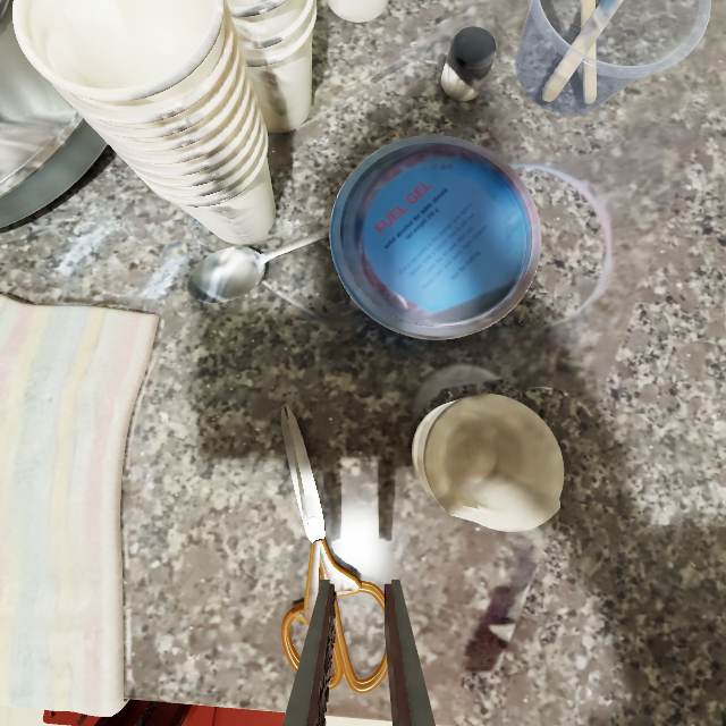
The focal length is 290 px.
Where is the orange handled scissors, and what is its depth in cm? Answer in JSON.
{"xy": [344, 585], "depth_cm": 14.7}
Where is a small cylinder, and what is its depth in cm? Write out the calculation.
Location: (469, 52)
Opposite edges: (447, 55), (489, 72)
Size in the image = √((489 − 447)² + (72 − 55)²) = 45 px
Actual size ≈ 2.7 cm
Distance from the camera = focal length × actual size ÷ size in the image = 290 × 2.7 ÷ 45 = 17.4 cm
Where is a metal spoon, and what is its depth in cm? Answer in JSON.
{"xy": [243, 271], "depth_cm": 16.5}
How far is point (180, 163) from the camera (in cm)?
10.3
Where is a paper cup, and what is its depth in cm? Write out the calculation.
Location: (511, 489)
Opposite edges: (487, 393), (487, 527)
Size in the image = 527 − 393 = 134 px
Actual size ≈ 6.1 cm
Distance from the camera = focal length × actual size ÷ size in the image = 290 × 6.1 ÷ 134 = 13.2 cm
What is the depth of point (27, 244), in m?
0.166
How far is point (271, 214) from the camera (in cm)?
16.2
